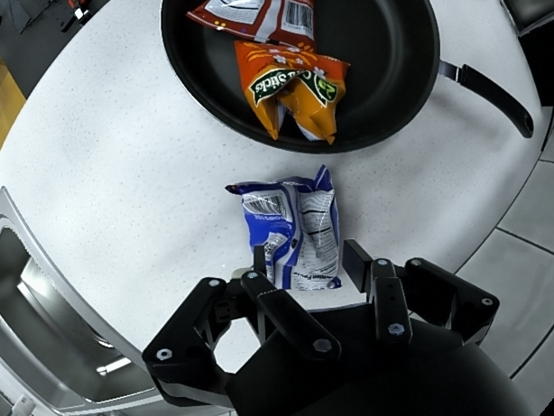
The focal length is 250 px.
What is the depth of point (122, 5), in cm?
21.4
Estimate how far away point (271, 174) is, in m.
0.262
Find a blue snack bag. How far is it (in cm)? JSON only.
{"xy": [300, 226], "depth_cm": 21.8}
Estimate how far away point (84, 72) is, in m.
0.226
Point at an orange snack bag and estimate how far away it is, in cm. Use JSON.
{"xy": [316, 79], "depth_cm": 17.2}
